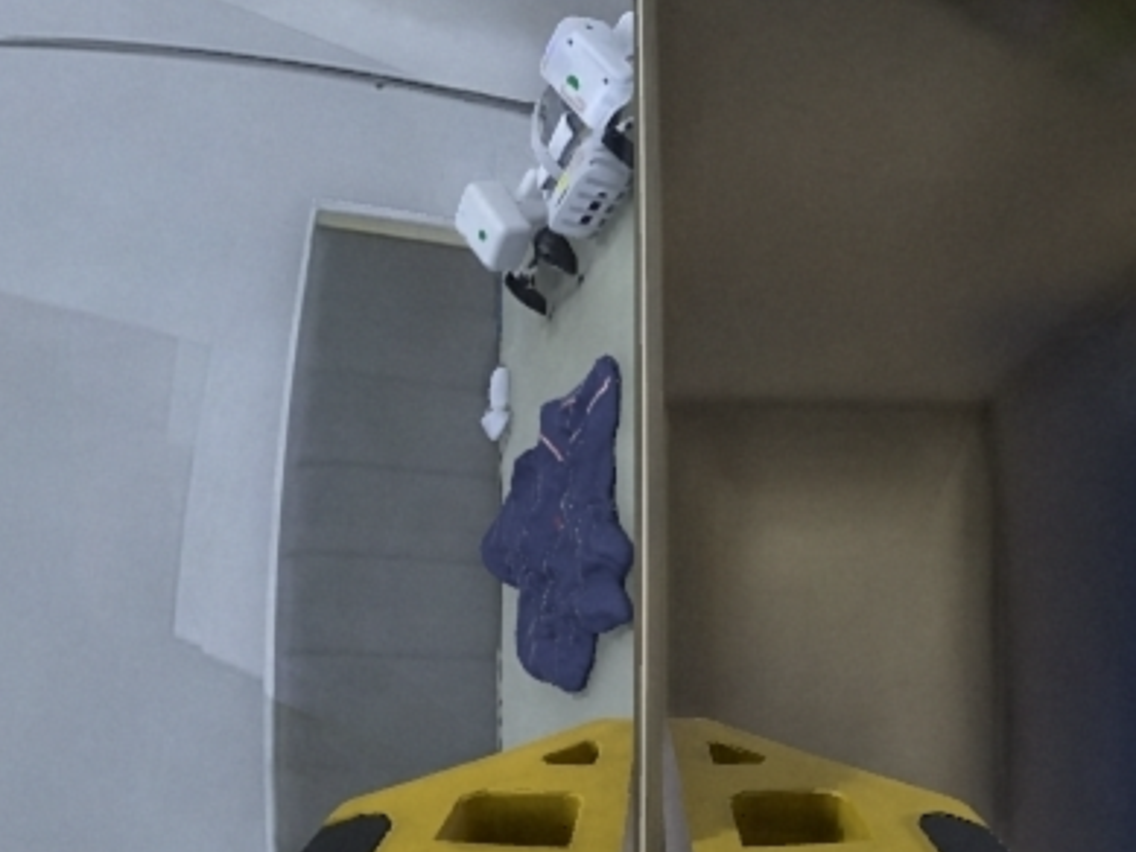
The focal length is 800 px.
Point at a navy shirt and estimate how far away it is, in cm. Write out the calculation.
Position in the image: (532, 535)
Opposite edges: (546, 403), (566, 691)
Size in the image = √((566 - 546)² + (691 - 403)²) = 289 px
True size ≈ 38.5 cm
Distance from the camera = focal length × true size / size in the image = 800 × 38.5 / 289 = 106.6 cm
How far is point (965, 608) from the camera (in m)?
0.28
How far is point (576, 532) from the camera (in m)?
0.94
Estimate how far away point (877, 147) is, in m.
0.15
